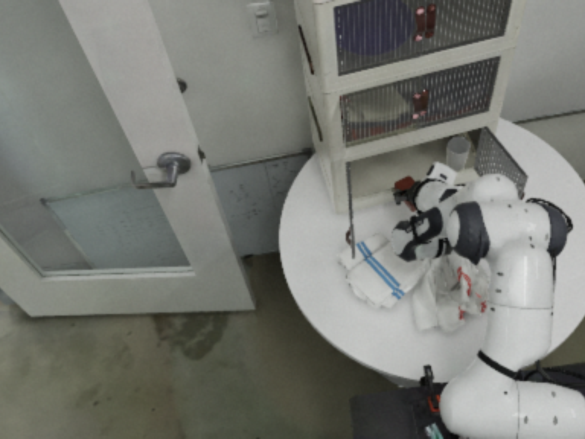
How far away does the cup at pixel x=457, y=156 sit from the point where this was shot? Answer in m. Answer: 1.96 m
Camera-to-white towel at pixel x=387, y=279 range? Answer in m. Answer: 1.83 m
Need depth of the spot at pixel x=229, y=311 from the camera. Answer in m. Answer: 2.70 m
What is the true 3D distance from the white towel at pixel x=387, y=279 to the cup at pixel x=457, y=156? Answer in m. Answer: 0.43 m
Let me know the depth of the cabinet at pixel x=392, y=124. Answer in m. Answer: 1.72 m
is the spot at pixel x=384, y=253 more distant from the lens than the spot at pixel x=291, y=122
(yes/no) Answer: no
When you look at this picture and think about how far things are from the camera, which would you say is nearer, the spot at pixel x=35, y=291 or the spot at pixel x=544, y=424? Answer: the spot at pixel x=544, y=424
